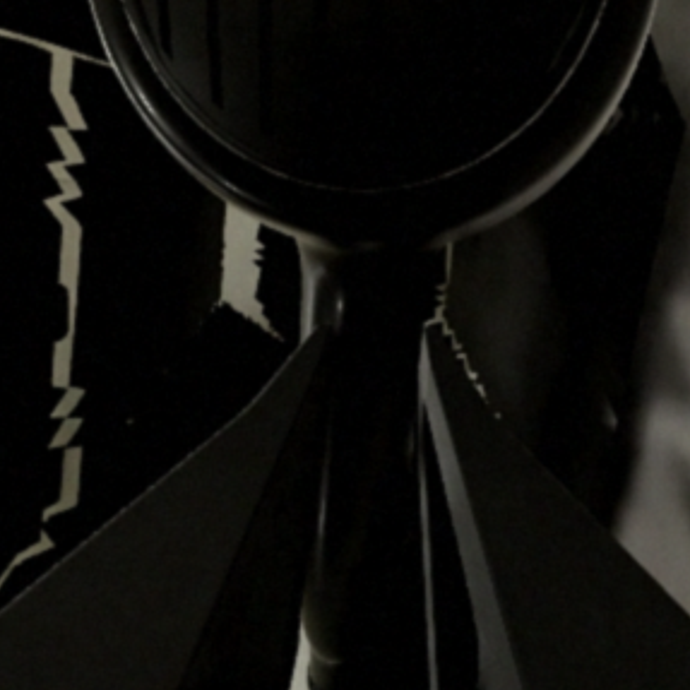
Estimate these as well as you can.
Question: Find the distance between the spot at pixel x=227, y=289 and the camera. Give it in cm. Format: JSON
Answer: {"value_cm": 43.6}

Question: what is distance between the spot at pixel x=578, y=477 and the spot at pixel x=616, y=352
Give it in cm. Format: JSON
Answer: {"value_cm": 4.0}

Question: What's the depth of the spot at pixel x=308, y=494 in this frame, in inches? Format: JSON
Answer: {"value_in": 3.9}

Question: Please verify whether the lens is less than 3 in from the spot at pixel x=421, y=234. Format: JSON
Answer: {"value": true}

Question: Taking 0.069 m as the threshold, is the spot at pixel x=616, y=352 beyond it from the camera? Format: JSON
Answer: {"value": true}

